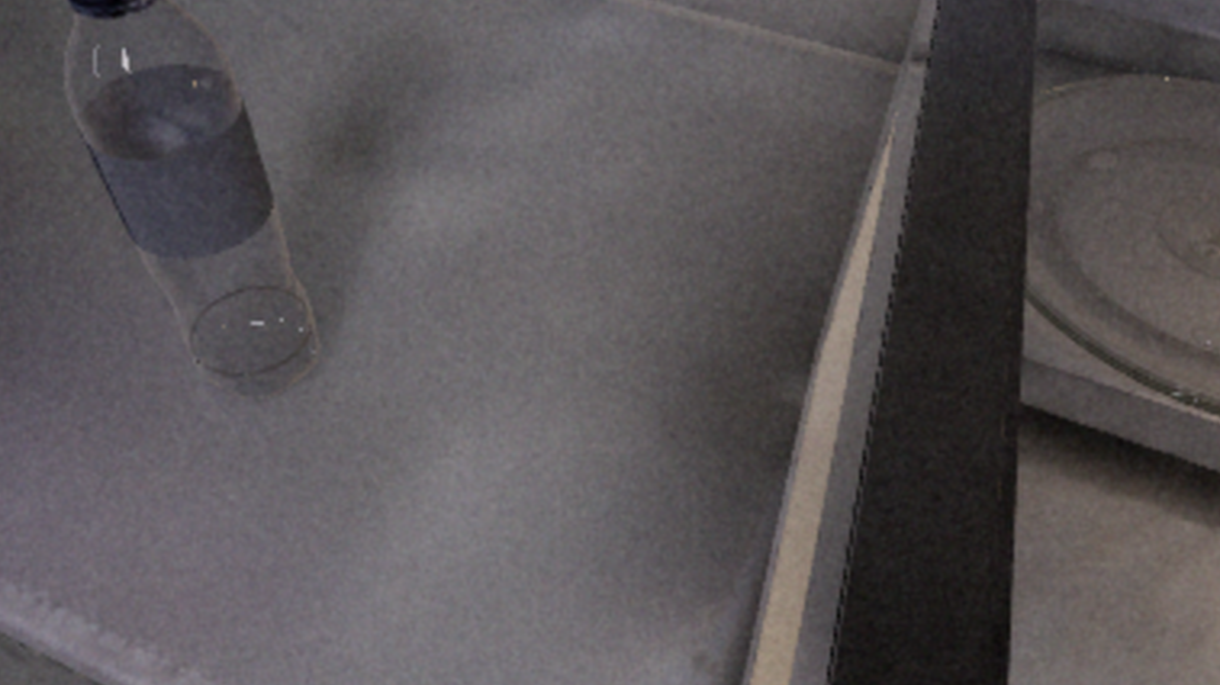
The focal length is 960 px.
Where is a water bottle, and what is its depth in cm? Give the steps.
Position in the image: (191, 175)
Opposite edges: (122, 221), (266, 173)
Span in pixels = sqrt((266 - 122)^2 + (221 - 173)^2) = 152 px
True span ≈ 6.0 cm
Depth = focal length * true span / span in pixels = 960 * 6.0 / 152 = 37.9 cm
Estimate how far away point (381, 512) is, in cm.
44.7
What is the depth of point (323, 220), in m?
0.569
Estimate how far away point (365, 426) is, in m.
0.477
